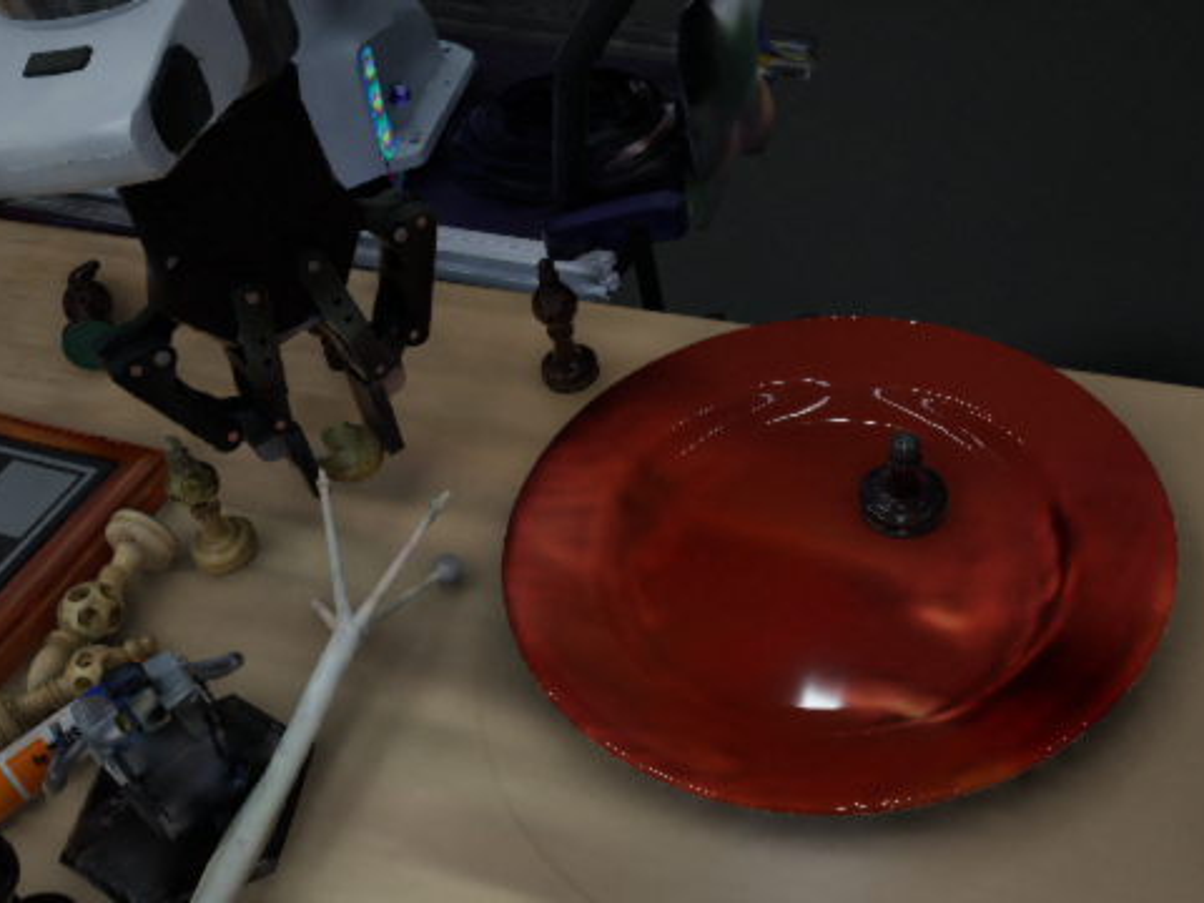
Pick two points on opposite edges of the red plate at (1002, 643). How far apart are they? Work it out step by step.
Physical size: about 25.4 cm
Edges: (502, 565), (1178, 565)
Apparent size = 1178 - 502 = 676 px
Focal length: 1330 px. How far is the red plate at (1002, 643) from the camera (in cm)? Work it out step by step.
Distance from the camera = focal length * physical size / apparent size = 1330 * 25.4 / 676 = 50.0 cm
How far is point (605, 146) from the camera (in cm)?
90.8
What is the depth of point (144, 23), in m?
0.387
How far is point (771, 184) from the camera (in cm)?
244.0
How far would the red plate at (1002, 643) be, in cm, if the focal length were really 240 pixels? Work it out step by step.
Distance from the camera = focal length * physical size / apparent size = 240 * 25.4 / 676 = 9.0 cm
